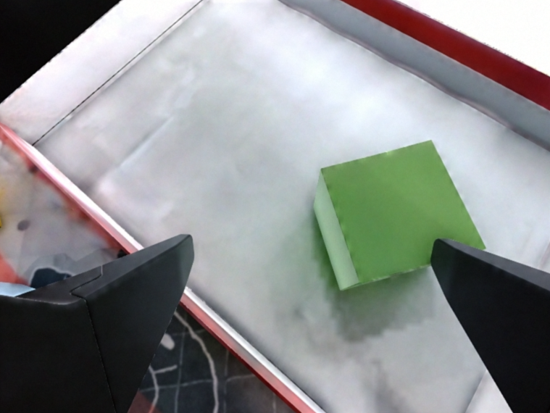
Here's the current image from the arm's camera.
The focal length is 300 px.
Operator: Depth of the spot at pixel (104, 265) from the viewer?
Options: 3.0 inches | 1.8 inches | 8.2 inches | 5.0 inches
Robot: 3.0 inches
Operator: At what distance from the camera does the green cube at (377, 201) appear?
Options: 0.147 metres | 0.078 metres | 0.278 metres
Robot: 0.147 metres
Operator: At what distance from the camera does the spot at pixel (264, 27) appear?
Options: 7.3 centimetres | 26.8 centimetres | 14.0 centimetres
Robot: 26.8 centimetres
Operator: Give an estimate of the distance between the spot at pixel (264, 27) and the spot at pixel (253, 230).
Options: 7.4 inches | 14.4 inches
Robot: 7.4 inches
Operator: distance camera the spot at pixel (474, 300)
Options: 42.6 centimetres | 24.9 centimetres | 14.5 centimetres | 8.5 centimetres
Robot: 8.5 centimetres
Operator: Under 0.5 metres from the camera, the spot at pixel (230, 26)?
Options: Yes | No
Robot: Yes
